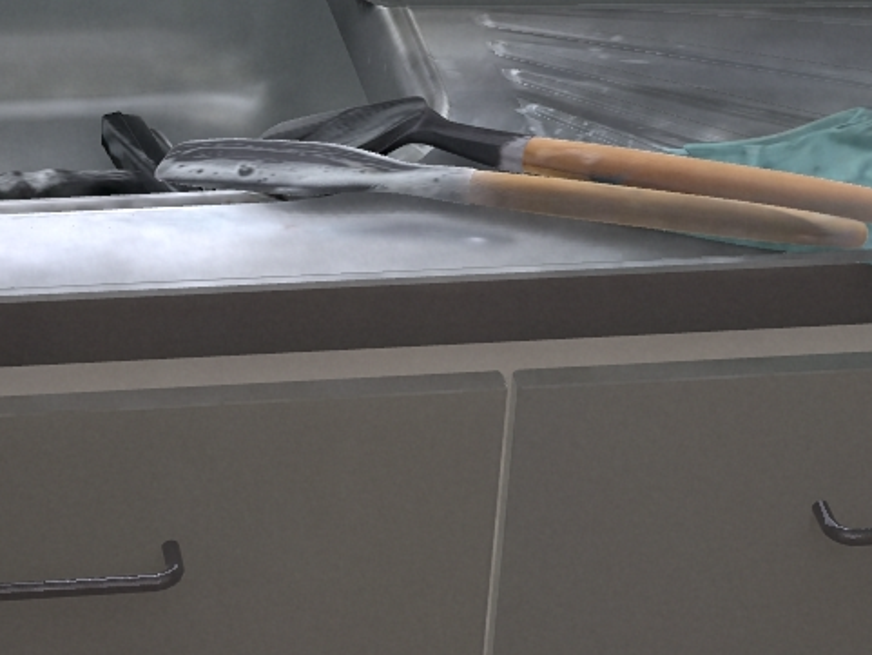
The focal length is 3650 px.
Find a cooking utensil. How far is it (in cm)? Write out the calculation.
Position in the image: (191, 166)
Edges: (167, 155), (862, 222)
Span in the image = sqrt((862 - 167)^2 + (222 - 155)^2) = 698 px
True span: about 29.2 cm
Depth = focal length * true span / span in the image = 3650 * 29.2 / 698 = 152.7 cm
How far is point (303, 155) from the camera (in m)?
1.527
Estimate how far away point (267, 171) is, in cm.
151.6
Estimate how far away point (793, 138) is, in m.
1.579
